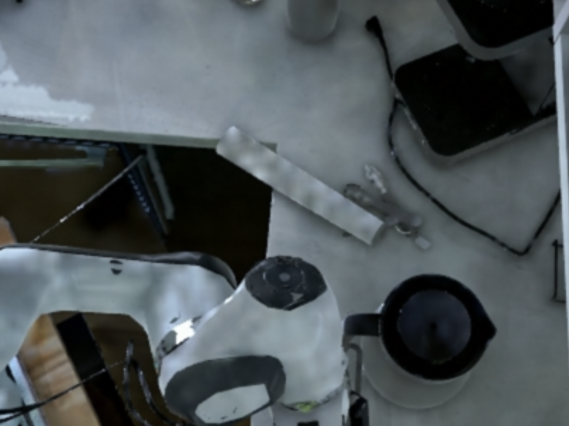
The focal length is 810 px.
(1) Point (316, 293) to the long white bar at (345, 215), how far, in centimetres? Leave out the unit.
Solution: 46.8
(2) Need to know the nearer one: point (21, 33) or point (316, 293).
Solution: point (316, 293)
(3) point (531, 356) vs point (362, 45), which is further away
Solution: point (362, 45)
